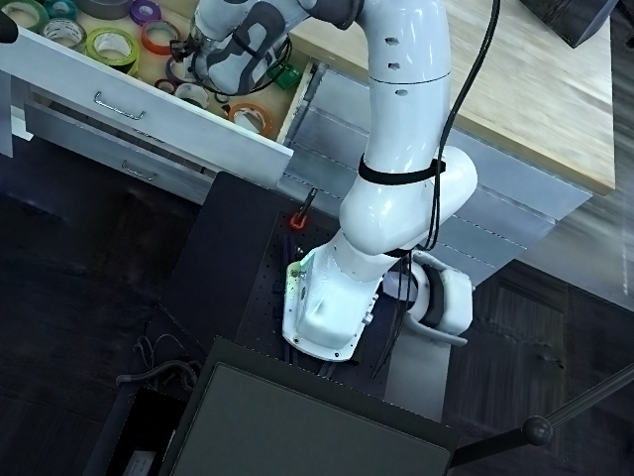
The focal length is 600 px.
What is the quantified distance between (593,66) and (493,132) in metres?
0.537

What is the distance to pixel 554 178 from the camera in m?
1.572

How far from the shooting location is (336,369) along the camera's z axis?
3.796 feet

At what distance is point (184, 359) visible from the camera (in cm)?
107.7

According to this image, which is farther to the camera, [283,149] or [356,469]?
[283,149]

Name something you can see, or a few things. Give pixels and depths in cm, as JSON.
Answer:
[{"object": "drawer", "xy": [481, 248], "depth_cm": 187.1}, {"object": "purple tape roll", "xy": [151, 5], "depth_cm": 148.8}]

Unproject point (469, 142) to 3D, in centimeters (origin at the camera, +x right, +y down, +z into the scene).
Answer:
(38.9, -24.5, 154.8)

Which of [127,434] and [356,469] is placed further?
[127,434]

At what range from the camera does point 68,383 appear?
1.718 metres

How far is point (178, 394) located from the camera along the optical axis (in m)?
1.044

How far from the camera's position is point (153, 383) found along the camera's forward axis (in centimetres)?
103.8

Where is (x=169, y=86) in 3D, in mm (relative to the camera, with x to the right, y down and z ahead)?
(-342, -351, 1404)

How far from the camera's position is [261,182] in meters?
1.408

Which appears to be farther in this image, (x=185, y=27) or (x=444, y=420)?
(x=444, y=420)

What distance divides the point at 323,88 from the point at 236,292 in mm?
622

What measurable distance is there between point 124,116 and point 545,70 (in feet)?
3.746

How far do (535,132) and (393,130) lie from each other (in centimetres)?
87.6

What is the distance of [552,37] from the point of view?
1.790 m
